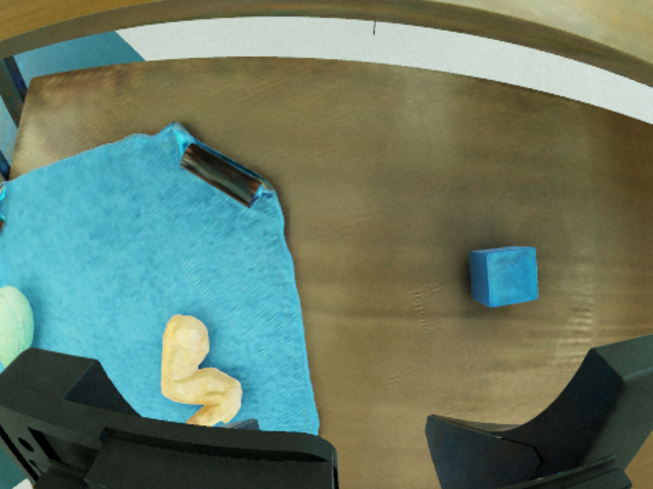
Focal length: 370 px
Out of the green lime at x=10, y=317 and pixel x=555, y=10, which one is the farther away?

The farther one is the green lime at x=10, y=317.

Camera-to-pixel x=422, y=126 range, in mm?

It's roughly 202 mm from the lens.

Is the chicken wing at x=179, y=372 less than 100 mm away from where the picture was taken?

No

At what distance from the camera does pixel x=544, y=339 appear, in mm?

It's 199 mm away.

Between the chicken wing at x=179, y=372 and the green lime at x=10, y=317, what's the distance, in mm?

Approximately 137 mm.

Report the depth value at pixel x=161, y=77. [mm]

Estimated at 212 mm.

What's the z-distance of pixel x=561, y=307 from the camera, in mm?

Approximately 198 mm.

